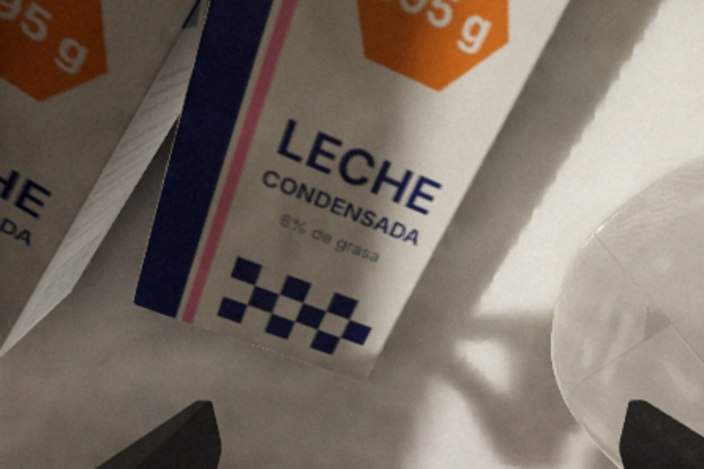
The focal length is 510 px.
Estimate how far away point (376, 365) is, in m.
0.18
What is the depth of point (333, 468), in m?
0.20
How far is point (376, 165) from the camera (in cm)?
10.7
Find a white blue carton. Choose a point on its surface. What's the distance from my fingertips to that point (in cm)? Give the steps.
Where the fingertips would meet: at (418, 423), depth ≈ 10.6 cm
White blue carton: at (305, 221), depth ≈ 11.3 cm
Forward = object depth − fingertip depth = 11.3 − 10.6 = 0.7 cm
Right of the fingertips ≈ -2.5 cm
Down from the fingertips ≈ -4.2 cm
Total distance = √(forward² + right² + down²) = √(0.7² + (-2.5)² + (-4.2)²) = 4.9 cm
